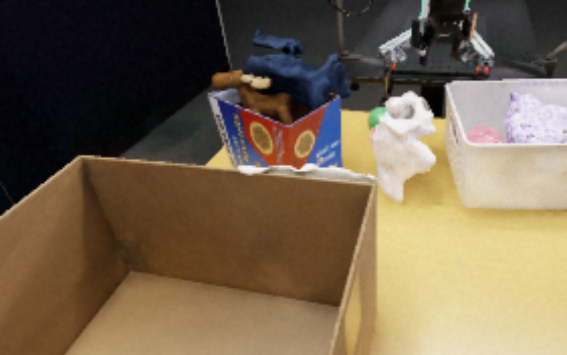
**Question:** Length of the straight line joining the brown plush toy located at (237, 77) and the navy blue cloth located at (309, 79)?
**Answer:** 0.156 metres

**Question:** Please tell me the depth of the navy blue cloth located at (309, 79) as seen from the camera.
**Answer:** 0.832 metres

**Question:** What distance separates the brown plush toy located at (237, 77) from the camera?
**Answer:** 0.884 metres

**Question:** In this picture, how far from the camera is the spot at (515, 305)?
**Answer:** 0.665 metres

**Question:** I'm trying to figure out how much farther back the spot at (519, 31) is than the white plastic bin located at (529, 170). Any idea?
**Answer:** 0.676 metres

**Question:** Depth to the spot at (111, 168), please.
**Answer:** 0.688 metres

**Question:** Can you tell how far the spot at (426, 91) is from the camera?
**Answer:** 1.286 metres

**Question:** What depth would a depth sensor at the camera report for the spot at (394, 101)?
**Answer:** 0.864 metres

